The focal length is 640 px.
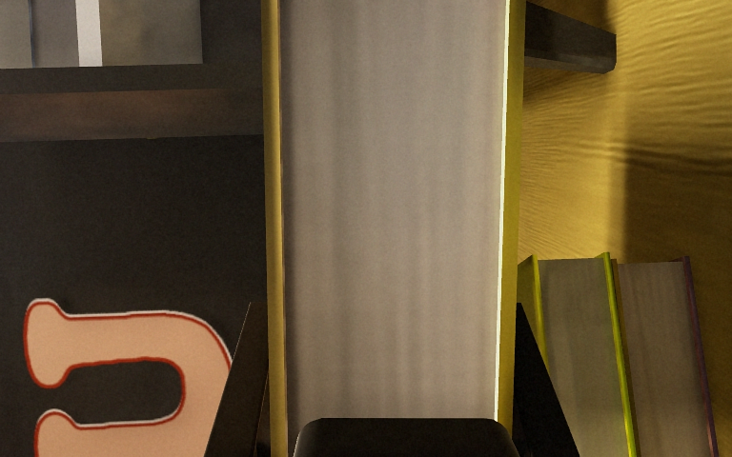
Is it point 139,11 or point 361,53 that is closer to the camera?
point 361,53

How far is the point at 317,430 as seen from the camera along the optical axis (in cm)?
6.8

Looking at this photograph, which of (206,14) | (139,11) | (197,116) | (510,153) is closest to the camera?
(510,153)

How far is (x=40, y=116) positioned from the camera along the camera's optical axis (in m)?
0.475

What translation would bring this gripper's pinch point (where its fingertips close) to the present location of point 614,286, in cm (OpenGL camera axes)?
(12.0, 0.0, -17.3)

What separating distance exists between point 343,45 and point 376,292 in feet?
0.131

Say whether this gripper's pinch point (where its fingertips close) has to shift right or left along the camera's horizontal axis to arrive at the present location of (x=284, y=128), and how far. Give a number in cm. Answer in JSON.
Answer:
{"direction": "left", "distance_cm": 1.7}

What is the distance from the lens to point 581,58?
0.402m

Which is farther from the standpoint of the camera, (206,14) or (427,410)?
(206,14)

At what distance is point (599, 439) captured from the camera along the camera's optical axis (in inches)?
11.99

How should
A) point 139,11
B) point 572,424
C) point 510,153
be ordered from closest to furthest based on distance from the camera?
point 510,153, point 572,424, point 139,11

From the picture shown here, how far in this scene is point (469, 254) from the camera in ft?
0.342

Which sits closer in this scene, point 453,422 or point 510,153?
point 453,422

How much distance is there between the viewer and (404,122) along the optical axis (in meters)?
0.101

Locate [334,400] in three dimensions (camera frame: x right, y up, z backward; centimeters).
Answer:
(-0.5, -2.9, -10.8)

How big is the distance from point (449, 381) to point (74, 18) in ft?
2.251

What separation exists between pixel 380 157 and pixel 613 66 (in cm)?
35.0

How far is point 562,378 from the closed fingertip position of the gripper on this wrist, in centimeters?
19.3

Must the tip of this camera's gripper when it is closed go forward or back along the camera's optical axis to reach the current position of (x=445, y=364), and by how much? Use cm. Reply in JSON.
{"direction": "back", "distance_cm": 4.0}

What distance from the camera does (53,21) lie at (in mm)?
664

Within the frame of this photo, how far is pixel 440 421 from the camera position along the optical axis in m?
0.070

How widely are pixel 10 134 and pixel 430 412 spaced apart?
2.010ft

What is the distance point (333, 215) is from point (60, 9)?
2.229 ft

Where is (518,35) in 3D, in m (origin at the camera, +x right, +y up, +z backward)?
(0.023, 0.029, -0.097)

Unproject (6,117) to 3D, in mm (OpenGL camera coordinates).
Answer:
(-268, 83, -474)

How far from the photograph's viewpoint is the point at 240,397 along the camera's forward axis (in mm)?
116

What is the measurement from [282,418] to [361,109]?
0.052 m
